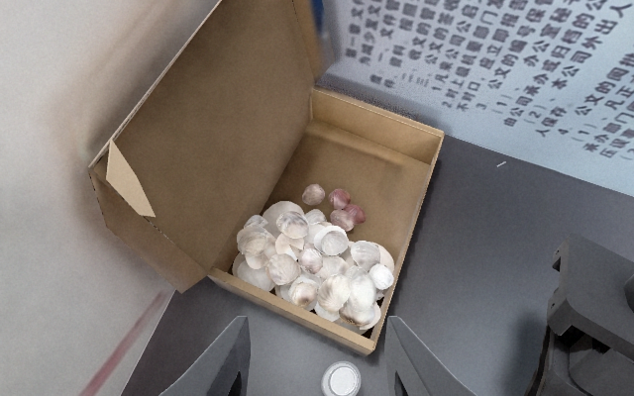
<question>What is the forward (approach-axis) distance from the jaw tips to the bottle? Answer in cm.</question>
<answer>7.4</answer>
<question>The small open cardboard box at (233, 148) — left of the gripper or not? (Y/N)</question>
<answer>Y</answer>
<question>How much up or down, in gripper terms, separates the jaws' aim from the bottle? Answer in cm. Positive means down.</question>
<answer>11.2</answer>
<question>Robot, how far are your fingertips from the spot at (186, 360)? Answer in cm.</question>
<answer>20.4</answer>
